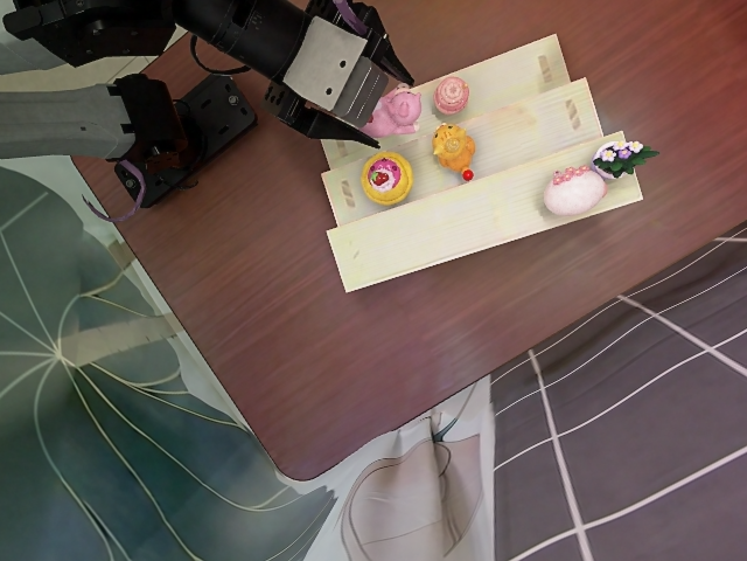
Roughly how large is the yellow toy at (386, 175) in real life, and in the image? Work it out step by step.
Physical span ≈ 5.5 cm
Endpoints: (386, 151), (386, 205)
Apparent span = 205 - 151 = 54 px
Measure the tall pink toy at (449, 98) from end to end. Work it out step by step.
Physical span ≈ 4.0 cm
Endpoints: (443, 113), (460, 78)
Apparent span = √((460 - 443)² + (113 - 78)²) = 39 px
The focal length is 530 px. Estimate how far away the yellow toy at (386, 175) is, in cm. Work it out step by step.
Depth = focal length × physical span / apparent span = 530 × 5.5 / 54 = 54.0 cm
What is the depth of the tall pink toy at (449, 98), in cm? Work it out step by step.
Depth = focal length × physical span / apparent span = 530 × 4.0 / 39 = 54.4 cm
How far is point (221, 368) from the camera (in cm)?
75.3
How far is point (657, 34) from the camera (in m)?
0.621
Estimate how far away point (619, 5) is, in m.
0.625
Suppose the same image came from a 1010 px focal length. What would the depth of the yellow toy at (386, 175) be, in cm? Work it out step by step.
Depth = focal length × physical span / apparent span = 1010 × 5.5 / 54 = 102.9 cm
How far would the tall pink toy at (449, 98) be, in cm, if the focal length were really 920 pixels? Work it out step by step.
Depth = focal length × physical span / apparent span = 920 × 4.0 / 39 = 94.4 cm
